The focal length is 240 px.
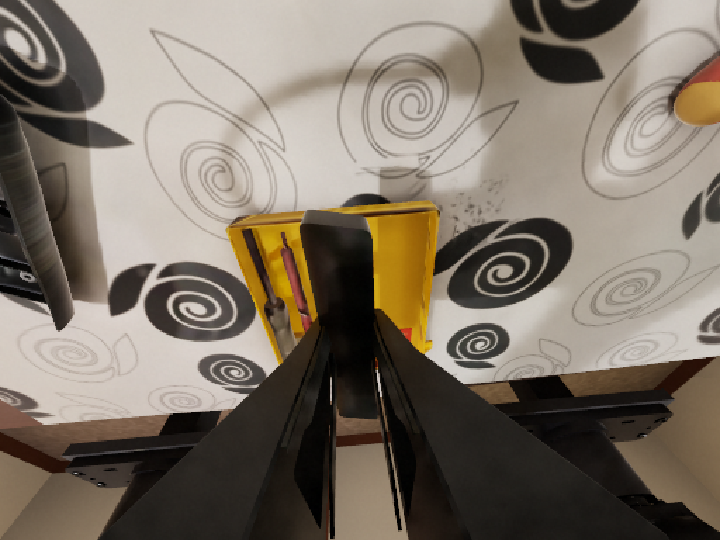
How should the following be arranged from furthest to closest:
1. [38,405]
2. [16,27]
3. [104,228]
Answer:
[38,405] > [104,228] > [16,27]

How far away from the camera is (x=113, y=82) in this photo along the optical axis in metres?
0.094

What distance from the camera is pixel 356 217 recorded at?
73 mm

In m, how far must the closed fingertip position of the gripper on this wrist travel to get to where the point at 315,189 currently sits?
0.069

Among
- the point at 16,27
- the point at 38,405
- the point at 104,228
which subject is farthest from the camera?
the point at 38,405

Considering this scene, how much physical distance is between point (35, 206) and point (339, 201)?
132mm

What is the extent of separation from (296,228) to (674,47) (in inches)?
6.92

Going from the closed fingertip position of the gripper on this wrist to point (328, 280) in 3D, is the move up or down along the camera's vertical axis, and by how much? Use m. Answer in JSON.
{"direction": "up", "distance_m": 0.019}

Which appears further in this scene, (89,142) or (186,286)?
(186,286)

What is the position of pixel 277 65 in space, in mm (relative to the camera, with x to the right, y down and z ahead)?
(-32, -79, 94)

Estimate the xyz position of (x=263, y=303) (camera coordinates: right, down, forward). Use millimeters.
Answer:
(-60, 21, 152)

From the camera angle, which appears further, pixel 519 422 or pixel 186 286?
pixel 519 422

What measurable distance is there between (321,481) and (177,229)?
133mm

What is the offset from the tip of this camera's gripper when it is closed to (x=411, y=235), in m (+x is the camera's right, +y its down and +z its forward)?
(0.033, -0.042, 0.035)

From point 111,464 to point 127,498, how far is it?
0.047m

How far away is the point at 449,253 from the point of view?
0.480 ft

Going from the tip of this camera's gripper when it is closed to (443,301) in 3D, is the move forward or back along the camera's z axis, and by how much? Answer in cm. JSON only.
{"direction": "forward", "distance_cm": 6.8}

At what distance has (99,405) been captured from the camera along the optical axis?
0.721 ft

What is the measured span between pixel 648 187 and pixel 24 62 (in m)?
0.283

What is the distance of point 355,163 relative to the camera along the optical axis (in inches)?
4.54

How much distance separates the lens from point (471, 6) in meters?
0.087

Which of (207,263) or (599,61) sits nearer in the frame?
(599,61)

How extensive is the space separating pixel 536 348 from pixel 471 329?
6.7 centimetres

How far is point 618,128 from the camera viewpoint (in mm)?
112

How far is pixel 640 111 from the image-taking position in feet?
0.357

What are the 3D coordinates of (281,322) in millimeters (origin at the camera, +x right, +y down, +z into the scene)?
(-49, 33, 151)

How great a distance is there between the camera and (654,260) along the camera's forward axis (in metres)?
0.157
